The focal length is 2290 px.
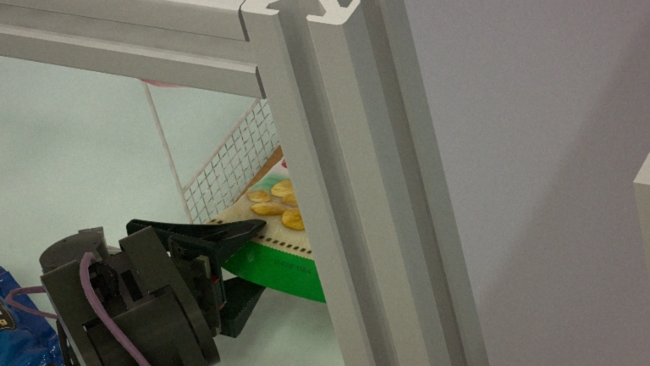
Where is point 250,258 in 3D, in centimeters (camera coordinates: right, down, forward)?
(-6.7, 6.8, 205.2)

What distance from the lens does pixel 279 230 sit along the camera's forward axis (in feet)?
6.723

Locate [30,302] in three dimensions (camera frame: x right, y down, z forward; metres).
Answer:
(-0.277, 0.113, 2.154)

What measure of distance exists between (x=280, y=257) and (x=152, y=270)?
387 mm

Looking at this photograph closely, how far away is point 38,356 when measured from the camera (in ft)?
6.876

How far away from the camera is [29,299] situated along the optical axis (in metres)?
2.156

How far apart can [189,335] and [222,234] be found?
409 mm

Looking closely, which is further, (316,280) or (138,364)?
(316,280)

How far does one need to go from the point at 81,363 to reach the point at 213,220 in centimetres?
43.1

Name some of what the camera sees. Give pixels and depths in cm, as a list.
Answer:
- shelf (271, 160): 226.4 cm

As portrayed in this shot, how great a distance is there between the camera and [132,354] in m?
1.610

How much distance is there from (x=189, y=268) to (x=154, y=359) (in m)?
0.366

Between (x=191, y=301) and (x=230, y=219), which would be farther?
(x=230, y=219)

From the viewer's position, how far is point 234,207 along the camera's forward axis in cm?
207.2

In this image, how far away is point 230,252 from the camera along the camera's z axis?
2005 mm

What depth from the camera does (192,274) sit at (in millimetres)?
1986

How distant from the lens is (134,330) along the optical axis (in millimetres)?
1625
